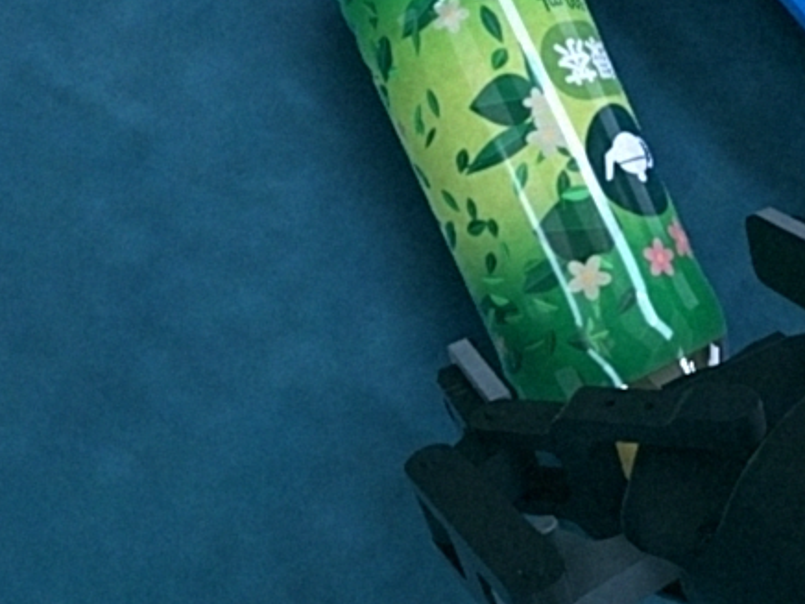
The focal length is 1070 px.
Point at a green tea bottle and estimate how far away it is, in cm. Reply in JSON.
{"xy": [534, 204], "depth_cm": 28.3}
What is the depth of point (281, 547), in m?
0.30
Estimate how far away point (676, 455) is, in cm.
21.3
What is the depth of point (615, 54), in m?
0.38
